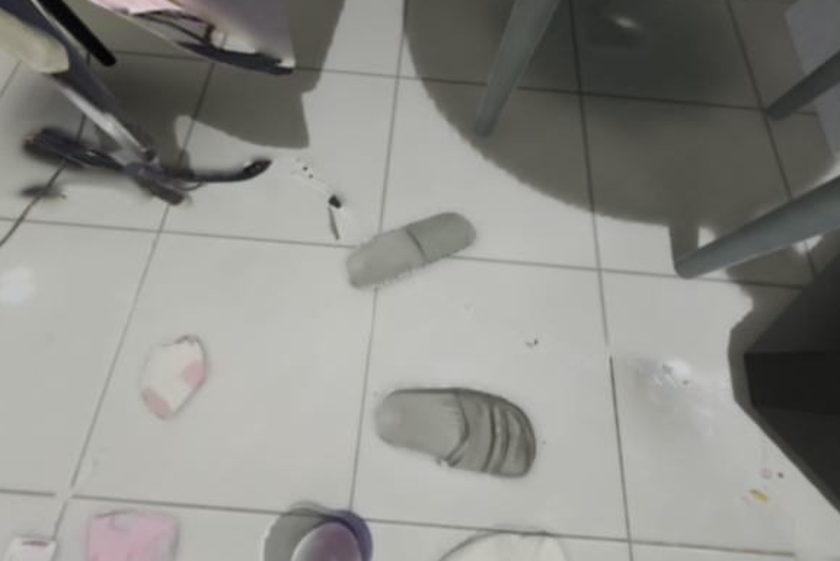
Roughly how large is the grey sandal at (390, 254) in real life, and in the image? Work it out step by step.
Real size ≈ 27.1 cm
Edge pixels: (346, 274), (467, 221)
Size in pixels = sqrt((467 - 346)^2 + (274 - 221)^2) = 132 px
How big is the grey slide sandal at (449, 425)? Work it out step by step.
Real size ≈ 27.5 cm
Edge pixels: (377, 413), (535, 441)
Size in pixels = sqrt((535 - 377)^2 + (441 - 413)^2) = 160 px
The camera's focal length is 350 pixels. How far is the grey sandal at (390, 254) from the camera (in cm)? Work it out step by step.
Depth = focal length * real size / size in pixels = 350 * 27.1 / 132 = 71.9 cm
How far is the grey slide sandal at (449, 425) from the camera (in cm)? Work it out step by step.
Depth = focal length * real size / size in pixels = 350 * 27.5 / 160 = 60.2 cm
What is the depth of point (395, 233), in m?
0.72
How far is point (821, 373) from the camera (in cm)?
52.1
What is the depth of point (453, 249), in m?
0.71
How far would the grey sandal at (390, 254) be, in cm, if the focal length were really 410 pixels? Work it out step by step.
Depth = focal length * real size / size in pixels = 410 * 27.1 / 132 = 84.2 cm
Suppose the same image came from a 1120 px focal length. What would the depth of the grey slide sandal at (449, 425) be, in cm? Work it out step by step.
Depth = focal length * real size / size in pixels = 1120 * 27.5 / 160 = 192.5 cm
